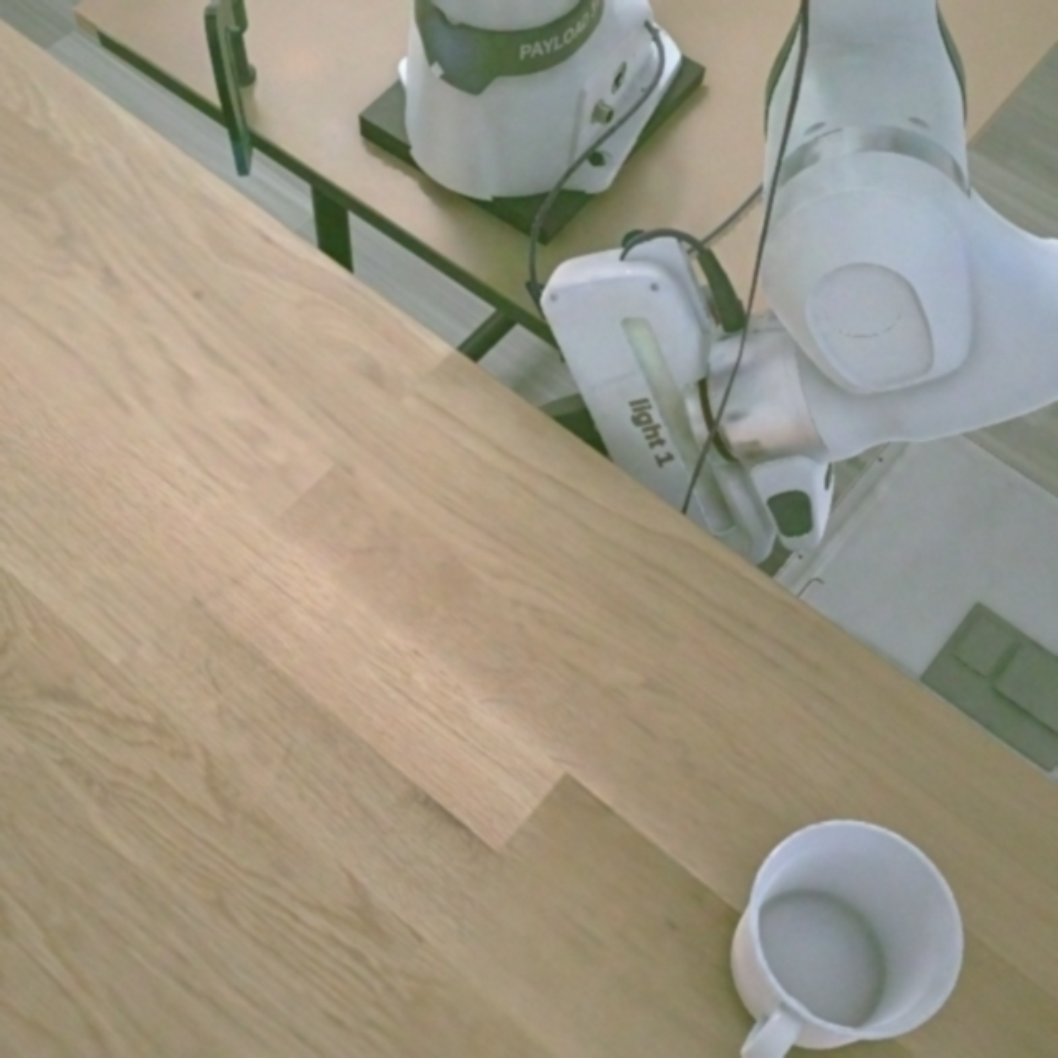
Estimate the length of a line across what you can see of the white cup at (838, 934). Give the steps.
Physical size ~ 9.4 cm
Opposite edges: (732, 947), (960, 921)
Size in pixels = sqrt((960 - 732)**2 + (947 - 921)**2) = 229 px
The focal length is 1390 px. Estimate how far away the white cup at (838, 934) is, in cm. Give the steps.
Distance from the camera = focal length * physical size / size in pixels = 1390 * 9.4 / 229 = 57.1 cm
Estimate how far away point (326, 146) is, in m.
1.022
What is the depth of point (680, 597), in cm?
70.2
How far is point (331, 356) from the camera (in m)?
0.760
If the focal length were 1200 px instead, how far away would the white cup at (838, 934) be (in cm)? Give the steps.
Distance from the camera = focal length * physical size / size in pixels = 1200 * 9.4 / 229 = 49.3 cm
